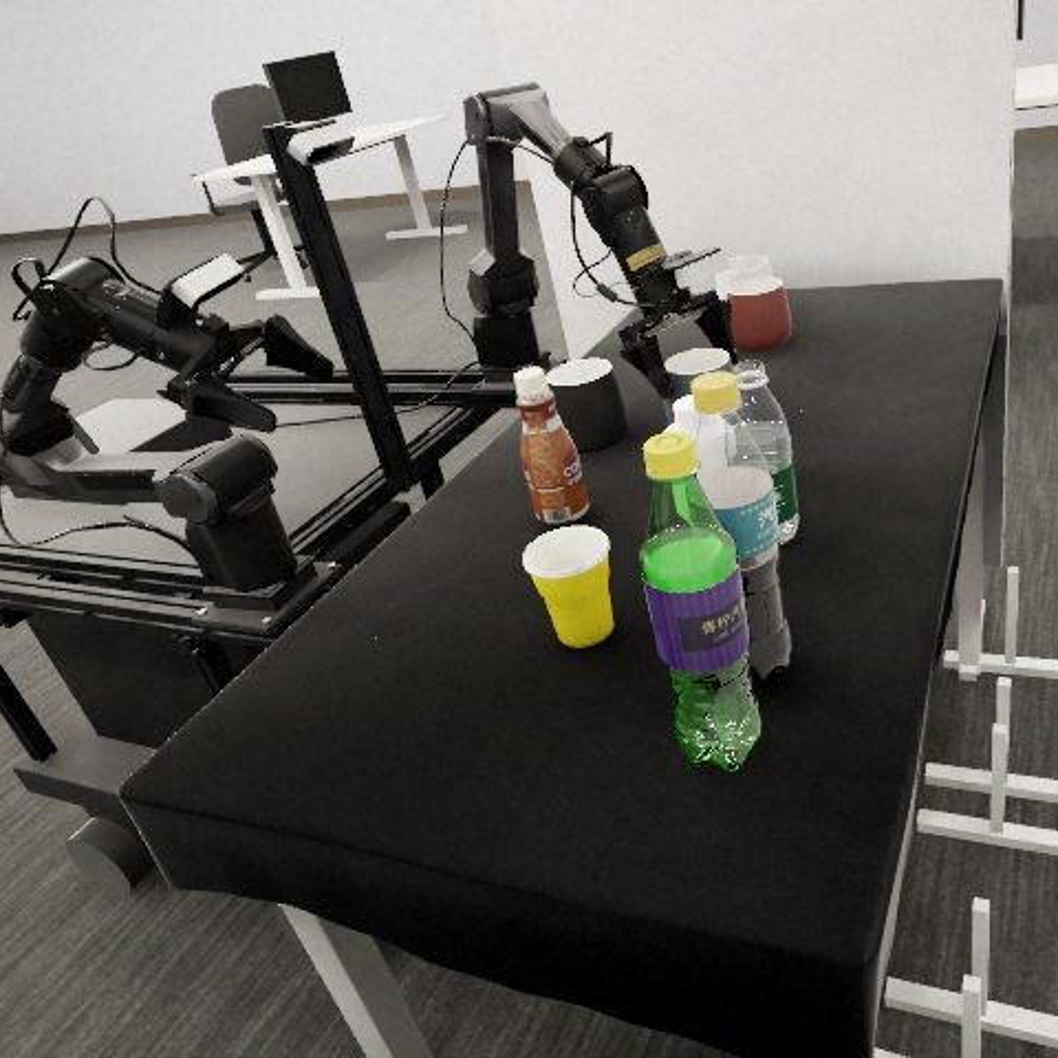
> Could you tell me the width of the green soda bottle at (693, 629) (inches)? Answer in JSON.
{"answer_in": 2.3}
> Say the depth of the orange coffee bottle at (552, 505). I need it in inches. Answer in JSON.
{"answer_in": 37.8}
> Who's closer to the camera, the yellow cup at (565, 545) or the green soda bottle at (693, 629)? Answer in JSON.
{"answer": "green soda bottle"}
